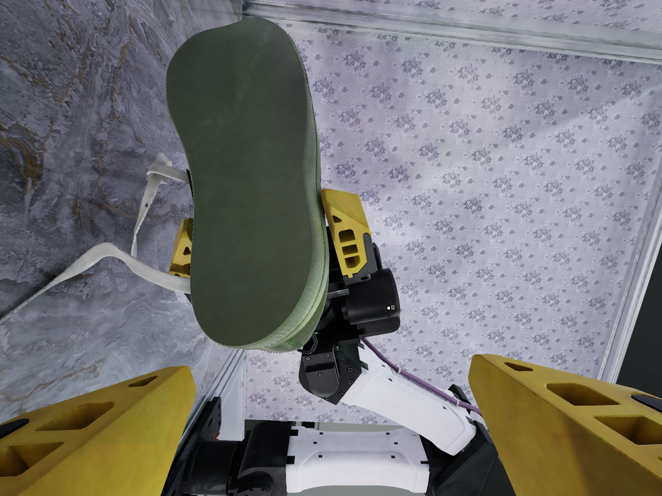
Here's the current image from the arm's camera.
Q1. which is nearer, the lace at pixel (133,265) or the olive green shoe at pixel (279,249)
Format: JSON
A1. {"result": "olive green shoe"}

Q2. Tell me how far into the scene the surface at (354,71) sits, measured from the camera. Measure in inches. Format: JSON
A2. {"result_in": 22.7}

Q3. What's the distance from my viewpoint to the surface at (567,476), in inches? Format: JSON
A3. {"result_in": 2.1}

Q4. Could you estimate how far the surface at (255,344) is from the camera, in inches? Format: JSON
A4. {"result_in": 4.7}

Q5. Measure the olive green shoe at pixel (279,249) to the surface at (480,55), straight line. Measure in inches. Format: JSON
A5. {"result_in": 28.2}

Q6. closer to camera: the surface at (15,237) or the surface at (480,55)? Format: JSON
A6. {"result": "surface at (15,237)"}

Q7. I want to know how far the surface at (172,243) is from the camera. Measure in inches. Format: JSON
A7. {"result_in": 12.2}

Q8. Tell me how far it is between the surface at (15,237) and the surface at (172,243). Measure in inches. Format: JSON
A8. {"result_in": 6.3}

